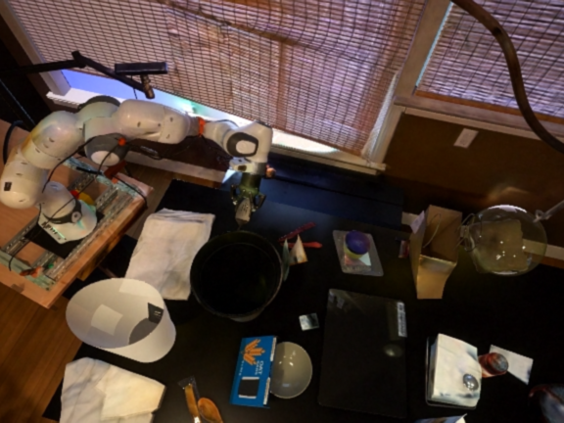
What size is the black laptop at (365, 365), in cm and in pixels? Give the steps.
Physical size ≈ 38.1 cm
Edge pixels: (361, 412), (373, 295)
Size in pixels = √((373 − 361)² + (412 − 295)²) = 118 px
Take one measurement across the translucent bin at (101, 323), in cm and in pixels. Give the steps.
Physical size ≈ 33.9 cm
Edge pixels: (71, 298), (176, 332)
Size in pixels = √((176 − 71)² + (332 − 298)²) = 110 px
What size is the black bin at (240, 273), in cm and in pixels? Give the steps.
Physical size ≈ 27.8 cm
Edge pixels: (204, 307), (269, 241)
Size in pixels = √((269 − 204)² + (307 − 241)²) = 93 px
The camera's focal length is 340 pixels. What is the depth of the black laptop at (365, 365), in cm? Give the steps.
Distance = focal length × physical size ÷ size in pixels = 340 × 38.1 ÷ 118 = 109.8 cm
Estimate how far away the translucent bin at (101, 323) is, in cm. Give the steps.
Distance = focal length × physical size ÷ size in pixels = 340 × 33.9 ÷ 110 = 104.8 cm
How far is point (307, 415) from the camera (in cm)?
108.3
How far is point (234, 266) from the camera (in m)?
1.243
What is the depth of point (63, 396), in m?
1.060
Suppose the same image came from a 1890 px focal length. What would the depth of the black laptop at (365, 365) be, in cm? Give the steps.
Distance = focal length × physical size ÷ size in pixels = 1890 × 38.1 ÷ 118 = 610.2 cm
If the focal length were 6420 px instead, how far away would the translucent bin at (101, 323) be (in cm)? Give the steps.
Distance = focal length × physical size ÷ size in pixels = 6420 × 33.9 ÷ 110 = 1978.5 cm
